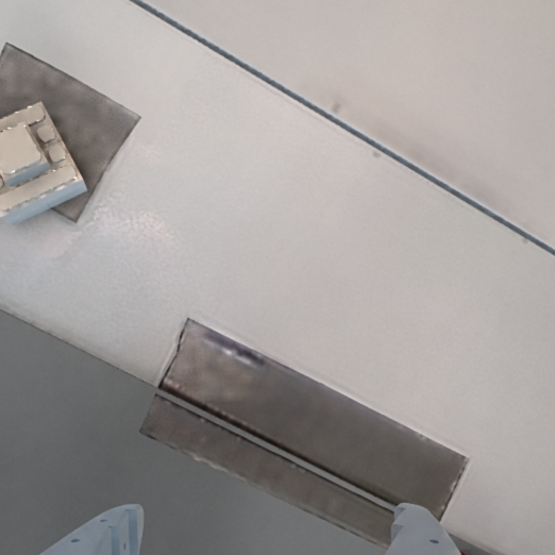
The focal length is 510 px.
- TCP lateral offset to the white toy brick at pixel (14, 148) (cm; positive means right): -6.6
- point (502, 207) distance (gripper tips) (cm): 20.0
- gripper tip distance to point (181, 314) (cm): 9.7
- TCP approach distance the white toy brick at pixel (14, 148) (cm): 4.8
